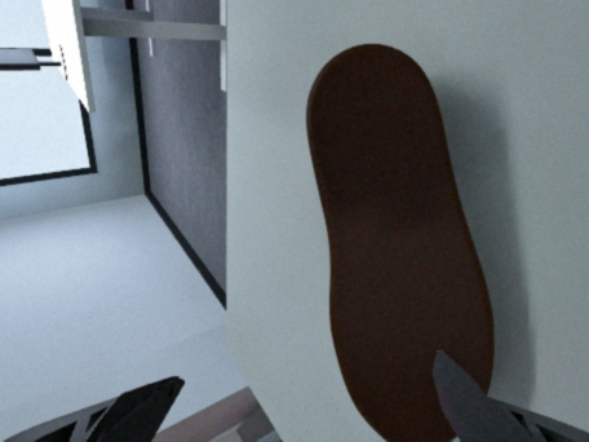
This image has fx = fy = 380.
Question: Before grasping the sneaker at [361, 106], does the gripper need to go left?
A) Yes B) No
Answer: B

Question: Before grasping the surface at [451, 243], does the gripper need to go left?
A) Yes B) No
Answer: B

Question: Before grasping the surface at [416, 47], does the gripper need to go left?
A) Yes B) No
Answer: B

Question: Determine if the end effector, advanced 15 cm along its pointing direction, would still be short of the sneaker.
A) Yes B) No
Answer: B

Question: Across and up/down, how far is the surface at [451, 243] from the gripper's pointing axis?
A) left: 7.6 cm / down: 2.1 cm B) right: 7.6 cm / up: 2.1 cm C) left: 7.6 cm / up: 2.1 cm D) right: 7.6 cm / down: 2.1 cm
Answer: B

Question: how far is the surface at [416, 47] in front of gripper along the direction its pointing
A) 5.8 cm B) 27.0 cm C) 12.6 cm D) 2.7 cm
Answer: C

